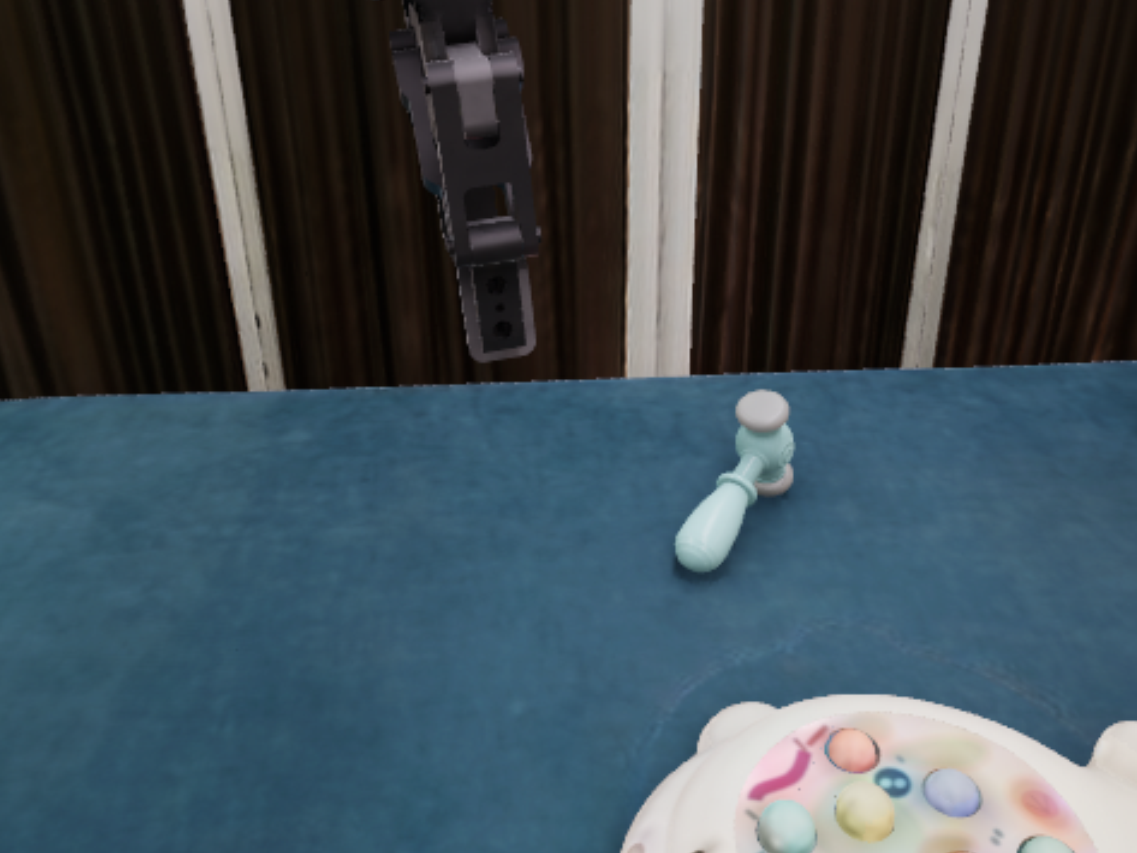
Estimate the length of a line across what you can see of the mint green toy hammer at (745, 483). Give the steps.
Actual size ~ 12.2 cm
Endpoints: (705, 571), (785, 399)
Size in the image = sqrt((785 - 705)**2 + (571 - 399)**2) = 190 px
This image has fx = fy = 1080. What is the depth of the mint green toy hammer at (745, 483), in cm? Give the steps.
Depth = focal length * actual size / size in the image = 1080 * 12.2 / 190 = 69.3 cm
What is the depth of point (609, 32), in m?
1.014
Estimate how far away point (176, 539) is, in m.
0.692
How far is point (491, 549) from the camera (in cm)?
68.3
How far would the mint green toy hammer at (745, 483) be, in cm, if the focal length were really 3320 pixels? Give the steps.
Depth = focal length * actual size / size in the image = 3320 * 12.2 / 190 = 213.2 cm
